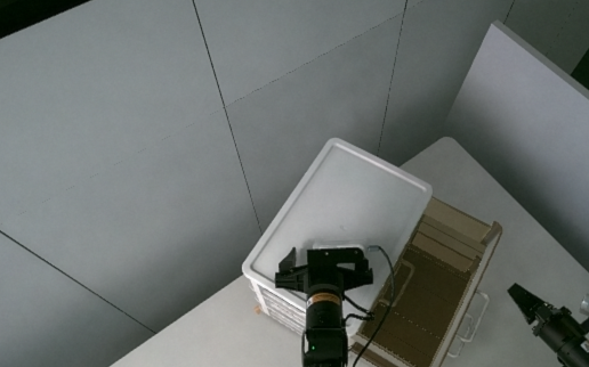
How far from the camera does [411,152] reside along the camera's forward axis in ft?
5.400

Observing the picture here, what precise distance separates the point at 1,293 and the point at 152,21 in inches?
23.57

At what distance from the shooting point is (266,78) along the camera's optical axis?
2.896ft

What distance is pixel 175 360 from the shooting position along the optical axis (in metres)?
1.130

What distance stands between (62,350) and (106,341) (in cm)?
13.2

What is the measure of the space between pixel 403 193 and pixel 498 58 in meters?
0.473

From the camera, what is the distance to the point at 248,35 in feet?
2.542

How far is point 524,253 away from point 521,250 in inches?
0.44

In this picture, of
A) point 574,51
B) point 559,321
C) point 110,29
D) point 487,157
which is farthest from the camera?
point 574,51

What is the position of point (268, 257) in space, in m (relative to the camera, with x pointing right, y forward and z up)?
(-0.046, 0.930, -0.135)

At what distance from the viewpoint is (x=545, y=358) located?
1085mm

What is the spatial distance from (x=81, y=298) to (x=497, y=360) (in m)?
0.917

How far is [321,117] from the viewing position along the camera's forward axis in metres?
1.104

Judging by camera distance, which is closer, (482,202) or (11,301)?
(11,301)

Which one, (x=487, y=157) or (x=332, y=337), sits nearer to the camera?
(x=332, y=337)

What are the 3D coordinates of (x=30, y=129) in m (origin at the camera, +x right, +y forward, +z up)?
(-0.347, 0.687, 0.072)

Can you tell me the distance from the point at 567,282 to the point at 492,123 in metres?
0.446

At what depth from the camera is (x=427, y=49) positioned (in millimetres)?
1147

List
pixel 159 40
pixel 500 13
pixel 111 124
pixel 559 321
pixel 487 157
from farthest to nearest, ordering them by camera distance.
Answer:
pixel 487 157 → pixel 500 13 → pixel 559 321 → pixel 111 124 → pixel 159 40

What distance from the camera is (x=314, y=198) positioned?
97.7 cm

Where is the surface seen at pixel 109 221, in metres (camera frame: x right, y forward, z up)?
(-0.340, 0.954, -0.070)

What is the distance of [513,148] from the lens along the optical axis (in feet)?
4.312
